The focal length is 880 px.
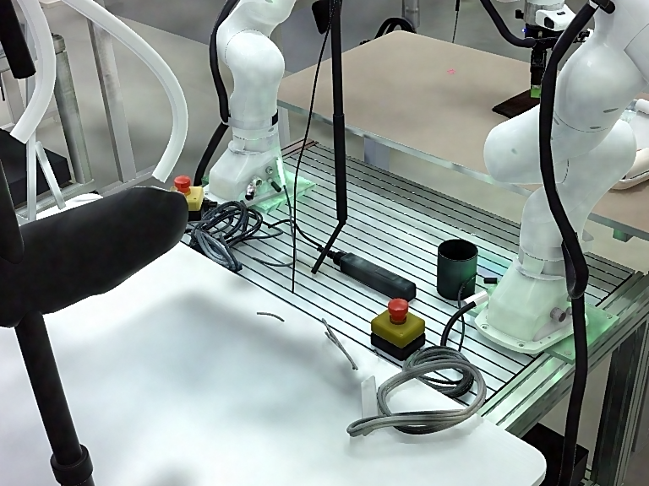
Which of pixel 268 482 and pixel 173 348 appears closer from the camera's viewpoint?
pixel 268 482

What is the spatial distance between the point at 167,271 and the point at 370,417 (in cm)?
58.1

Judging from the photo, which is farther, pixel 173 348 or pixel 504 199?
pixel 504 199

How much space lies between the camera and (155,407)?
138.4cm

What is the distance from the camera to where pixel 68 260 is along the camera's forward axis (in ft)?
2.401

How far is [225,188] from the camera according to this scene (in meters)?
2.076

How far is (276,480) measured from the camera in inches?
49.03

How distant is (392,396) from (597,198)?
0.507 m

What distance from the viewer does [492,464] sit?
1250 millimetres

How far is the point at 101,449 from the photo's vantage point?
1.314m

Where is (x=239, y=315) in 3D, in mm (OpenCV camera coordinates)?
(-152, 131, 1575)

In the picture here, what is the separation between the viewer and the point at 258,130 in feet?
6.742

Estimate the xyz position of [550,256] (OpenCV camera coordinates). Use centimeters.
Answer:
(40.5, 2.3, 157.0)

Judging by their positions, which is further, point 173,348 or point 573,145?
point 173,348

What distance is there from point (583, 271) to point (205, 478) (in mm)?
654

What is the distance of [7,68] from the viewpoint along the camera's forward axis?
306.4cm

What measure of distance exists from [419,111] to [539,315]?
2.530 feet
